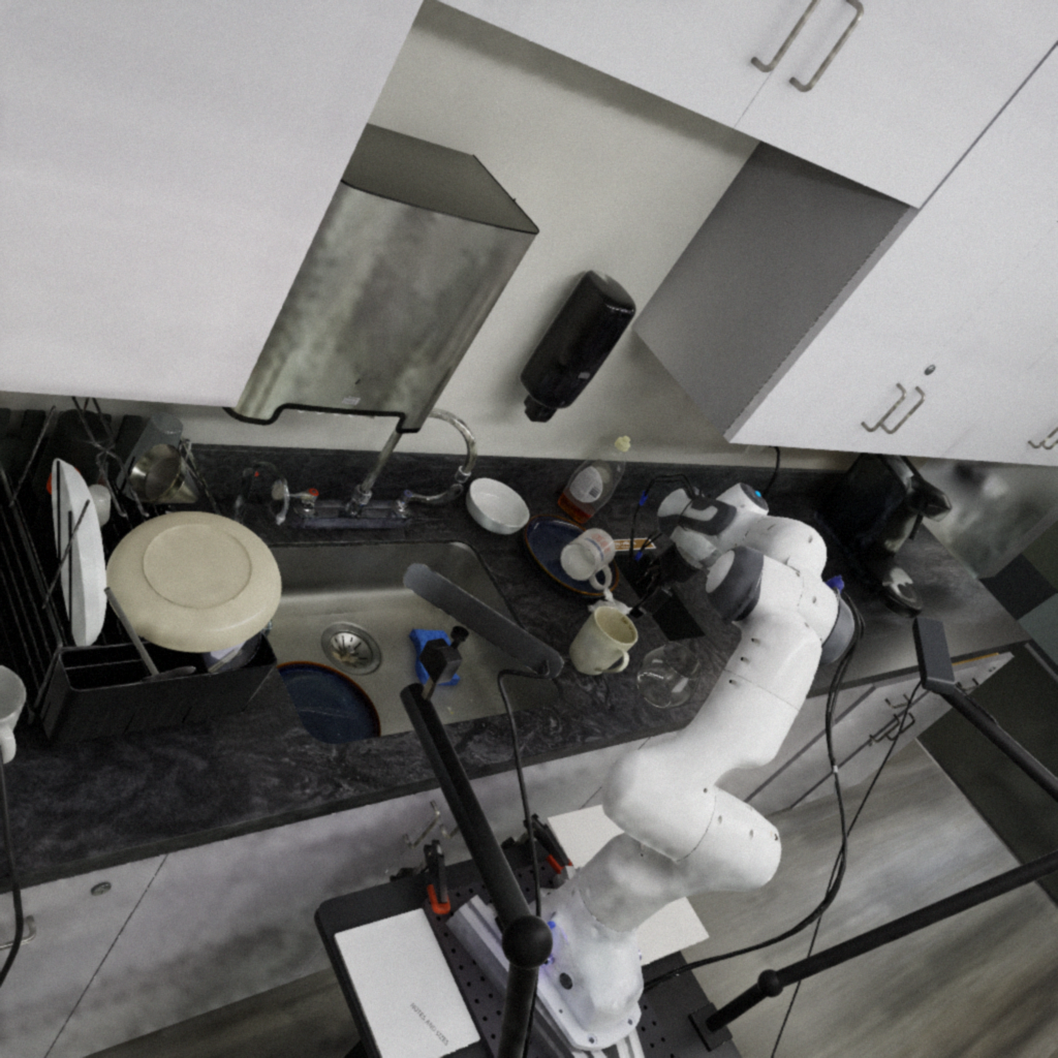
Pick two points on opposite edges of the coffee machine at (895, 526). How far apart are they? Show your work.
Physical size ≈ 31.2 cm
Edges: (853, 572), (935, 486)
Size in pixels = √((935 − 853)² + (572 − 486)²) = 119 px
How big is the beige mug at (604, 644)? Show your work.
Physical size ≈ 13.1 cm
Edges: (586, 674), (624, 614)
Size in pixels = √((624 − 586)² + (674 − 614)²) = 71 px
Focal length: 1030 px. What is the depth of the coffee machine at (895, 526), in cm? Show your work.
Depth = focal length × physical size / size in pixels = 1030 × 31.2 / 119 = 270.1 cm
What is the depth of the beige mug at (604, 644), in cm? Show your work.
Depth = focal length × physical size / size in pixels = 1030 × 13.1 / 71 = 190.0 cm
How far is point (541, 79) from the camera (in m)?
1.452
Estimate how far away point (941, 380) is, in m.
2.092
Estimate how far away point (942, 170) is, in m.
1.532
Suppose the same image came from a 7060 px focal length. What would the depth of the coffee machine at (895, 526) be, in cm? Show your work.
Depth = focal length × physical size / size in pixels = 7060 × 31.2 / 119 = 1851.0 cm
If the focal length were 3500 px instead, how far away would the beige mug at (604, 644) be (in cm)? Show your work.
Depth = focal length × physical size / size in pixels = 3500 × 13.1 / 71 = 645.8 cm
